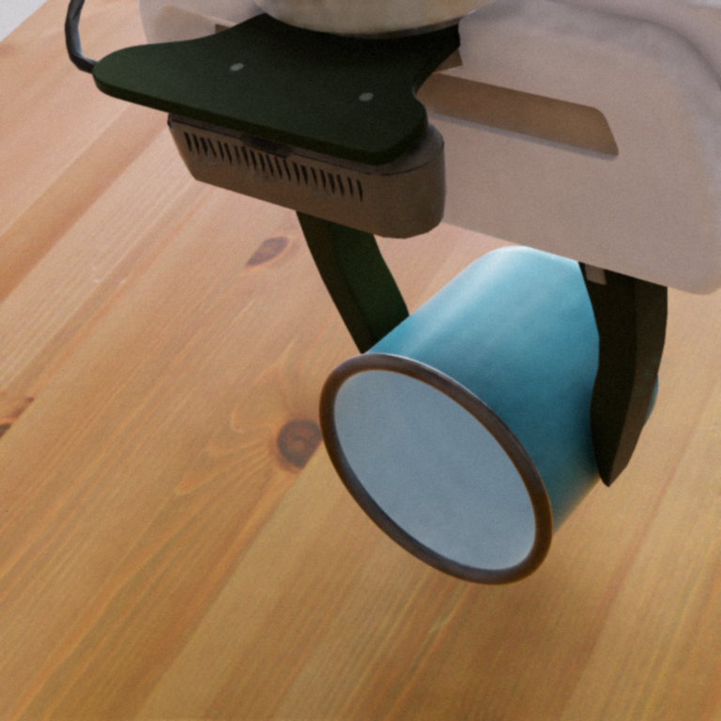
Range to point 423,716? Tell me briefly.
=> 57.3cm or so.
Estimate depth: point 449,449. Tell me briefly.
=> 59.6cm from the camera.
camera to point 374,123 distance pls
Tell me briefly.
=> It's roughly 41.9cm from the lens.
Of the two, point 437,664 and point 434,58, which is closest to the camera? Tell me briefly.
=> Point 434,58.
